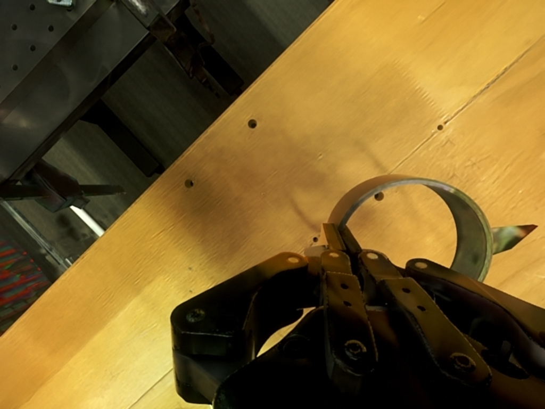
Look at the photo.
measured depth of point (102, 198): 1171 mm
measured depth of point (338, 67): 253 mm
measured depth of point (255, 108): 261 mm
